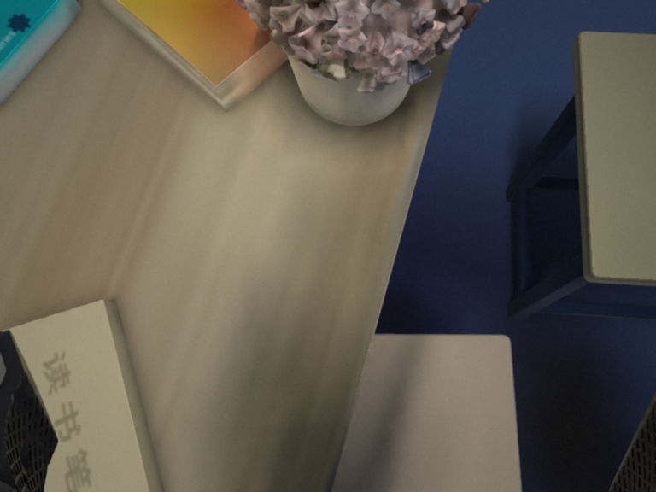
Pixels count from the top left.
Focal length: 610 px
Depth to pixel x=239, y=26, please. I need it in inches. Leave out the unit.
14.5

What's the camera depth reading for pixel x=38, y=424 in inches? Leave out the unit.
4.3

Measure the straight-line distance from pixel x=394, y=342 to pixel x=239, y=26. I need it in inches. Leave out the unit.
14.5

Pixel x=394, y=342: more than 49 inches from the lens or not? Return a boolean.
False

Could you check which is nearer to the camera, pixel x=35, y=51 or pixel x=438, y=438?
pixel x=35, y=51

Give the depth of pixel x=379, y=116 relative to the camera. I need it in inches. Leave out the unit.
14.8

